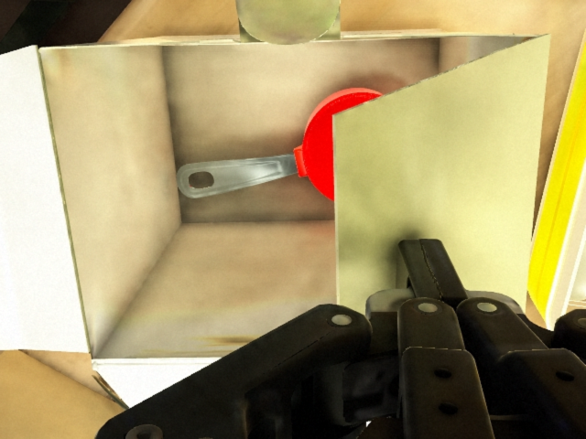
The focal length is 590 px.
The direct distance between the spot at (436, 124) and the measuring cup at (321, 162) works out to 183 millimetres.
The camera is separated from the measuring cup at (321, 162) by 343 millimetres.
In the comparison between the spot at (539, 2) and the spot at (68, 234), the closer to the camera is the spot at (68, 234).
